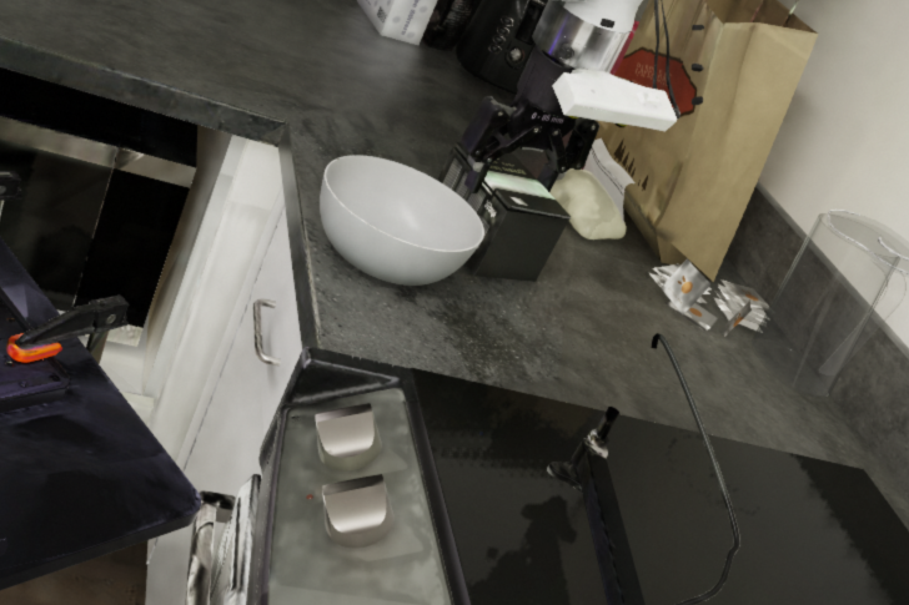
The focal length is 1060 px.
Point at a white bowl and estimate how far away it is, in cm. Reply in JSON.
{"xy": [428, 236], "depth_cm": 111.4}
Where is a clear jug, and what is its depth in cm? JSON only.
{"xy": [804, 309], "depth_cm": 115.9}
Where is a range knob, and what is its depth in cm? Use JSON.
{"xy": [339, 450], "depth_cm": 79.9}
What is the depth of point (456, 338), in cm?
99.7
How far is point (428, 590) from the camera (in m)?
0.70
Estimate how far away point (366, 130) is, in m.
1.33
